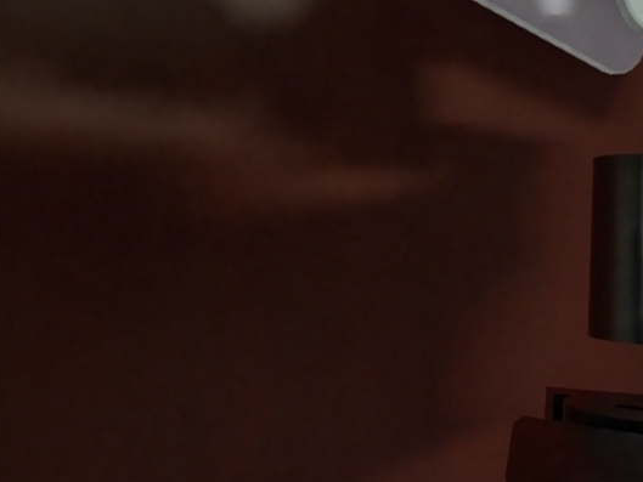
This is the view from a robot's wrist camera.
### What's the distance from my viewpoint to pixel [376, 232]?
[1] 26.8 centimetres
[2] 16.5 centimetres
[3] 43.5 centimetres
[2]

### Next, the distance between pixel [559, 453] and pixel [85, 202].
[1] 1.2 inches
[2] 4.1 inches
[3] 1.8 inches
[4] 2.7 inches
[2]

